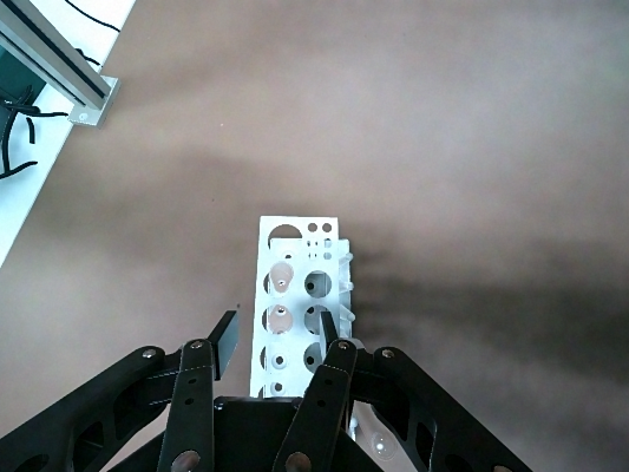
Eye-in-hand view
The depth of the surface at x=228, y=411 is 7.3 cm.
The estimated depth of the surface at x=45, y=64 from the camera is 24.5 cm.
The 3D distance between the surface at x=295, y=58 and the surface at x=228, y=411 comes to 45.0 cm.
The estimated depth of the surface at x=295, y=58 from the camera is 37.1 cm.
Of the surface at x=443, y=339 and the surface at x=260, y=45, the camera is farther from the surface at x=260, y=45.
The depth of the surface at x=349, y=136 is 34.8 cm.
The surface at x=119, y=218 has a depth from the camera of 29.3 cm.
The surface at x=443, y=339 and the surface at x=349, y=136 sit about 29.5 cm from each other.
